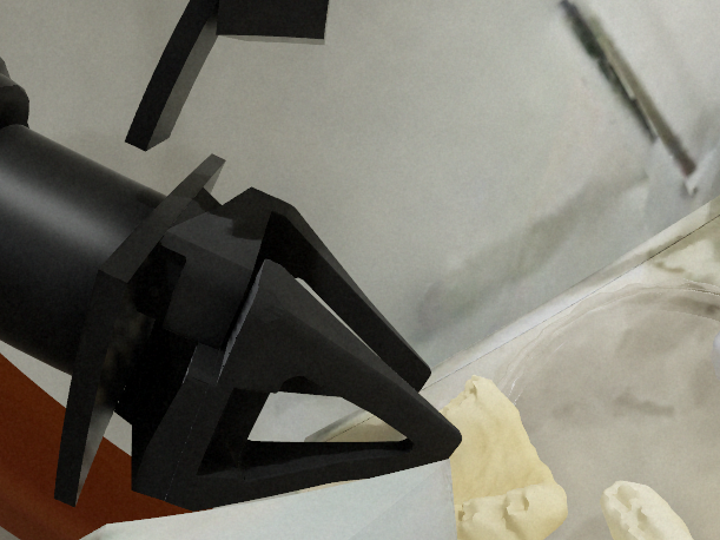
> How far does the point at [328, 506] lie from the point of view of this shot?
2.4 inches
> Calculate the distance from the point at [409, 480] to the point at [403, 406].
2.0 inches
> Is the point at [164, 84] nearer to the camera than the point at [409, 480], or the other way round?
the point at [409, 480]
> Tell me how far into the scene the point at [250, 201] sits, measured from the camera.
6.3 inches
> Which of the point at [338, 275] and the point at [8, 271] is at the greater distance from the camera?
the point at [338, 275]
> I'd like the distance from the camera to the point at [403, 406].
5.0 inches
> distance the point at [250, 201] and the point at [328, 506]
4.5 inches
